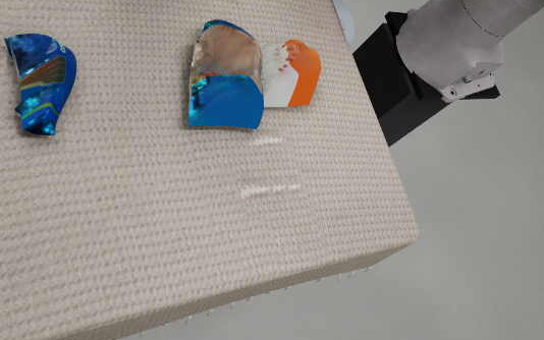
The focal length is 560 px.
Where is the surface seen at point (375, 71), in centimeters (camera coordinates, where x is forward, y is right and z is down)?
(98.0, 18.4, -17.7)

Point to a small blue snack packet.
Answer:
(51,89)

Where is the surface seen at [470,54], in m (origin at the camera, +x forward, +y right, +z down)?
(0.858, 0.314, -0.185)

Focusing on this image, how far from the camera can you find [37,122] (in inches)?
23.23

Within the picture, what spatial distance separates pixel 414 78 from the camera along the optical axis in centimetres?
91.3

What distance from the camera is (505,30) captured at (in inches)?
32.00

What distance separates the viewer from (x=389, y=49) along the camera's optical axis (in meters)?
0.943

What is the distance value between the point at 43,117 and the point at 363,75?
0.588 m

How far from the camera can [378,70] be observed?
97.3cm

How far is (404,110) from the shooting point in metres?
0.981

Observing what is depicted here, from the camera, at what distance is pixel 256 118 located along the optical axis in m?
0.712

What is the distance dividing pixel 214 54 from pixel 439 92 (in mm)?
419

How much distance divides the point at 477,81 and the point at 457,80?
73mm

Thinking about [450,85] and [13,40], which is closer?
[13,40]

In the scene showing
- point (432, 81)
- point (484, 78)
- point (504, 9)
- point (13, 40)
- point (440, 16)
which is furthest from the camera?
point (484, 78)

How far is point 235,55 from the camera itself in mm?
705

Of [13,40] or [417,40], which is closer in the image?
[13,40]

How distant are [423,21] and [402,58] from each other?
0.068 m
